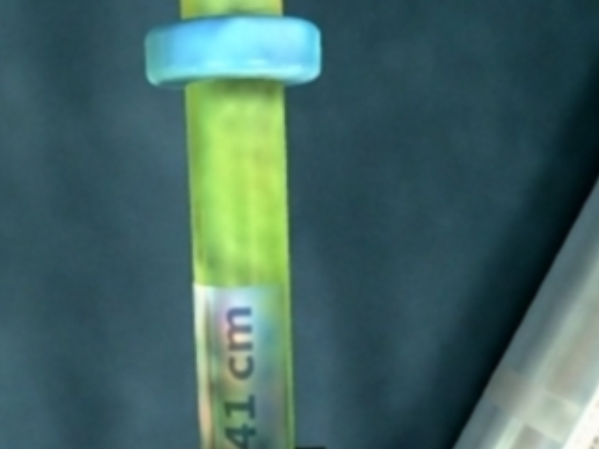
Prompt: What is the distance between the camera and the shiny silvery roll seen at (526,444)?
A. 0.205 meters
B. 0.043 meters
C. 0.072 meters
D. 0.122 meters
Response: A

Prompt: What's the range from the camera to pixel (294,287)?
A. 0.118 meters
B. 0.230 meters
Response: B

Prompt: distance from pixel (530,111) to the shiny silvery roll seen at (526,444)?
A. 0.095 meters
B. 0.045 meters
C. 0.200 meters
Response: A

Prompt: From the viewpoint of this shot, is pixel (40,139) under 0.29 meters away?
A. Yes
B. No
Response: A

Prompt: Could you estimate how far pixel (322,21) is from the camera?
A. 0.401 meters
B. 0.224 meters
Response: B

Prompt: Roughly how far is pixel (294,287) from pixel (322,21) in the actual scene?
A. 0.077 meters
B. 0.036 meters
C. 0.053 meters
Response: A

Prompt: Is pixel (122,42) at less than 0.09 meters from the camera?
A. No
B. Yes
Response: A

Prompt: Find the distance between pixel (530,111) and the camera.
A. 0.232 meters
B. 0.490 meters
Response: A

